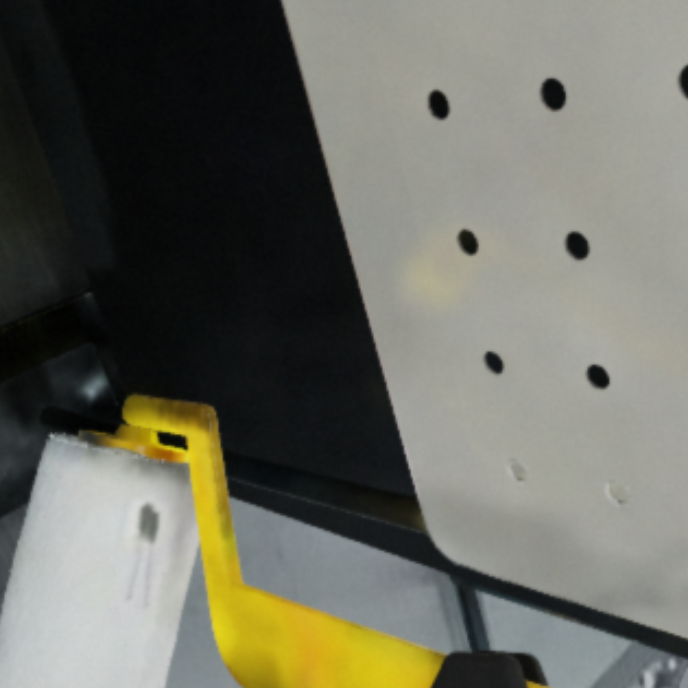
[request] Please give distance of pixel (442, 352) from the yellow handled paint roller @ (110, 634). No need to be exact.
[reply] 4 inches.
[request] depth of the yellow handled paint roller @ (110, 634)
No need to be exact.
[reply] 9 inches.
[request] Camera distance of pixel (634, 156)? No need to be exact.
[reply] 8 inches.
[request] Tell me if pixel (328, 488) is farther away than pixel (464, 457).
[reply] Yes.
[request] Which one is closer to the lens, pixel (442, 352) or pixel (608, 171), in this image?
[reply] Pixel (608, 171).
[request] How far away does pixel (459, 175) sit from the point where this was shot? No need to be exact.
[reply] 9 inches.
[request] camera to pixel (625, 378) distance pls
No need to be exact.
[reply] 9 inches.
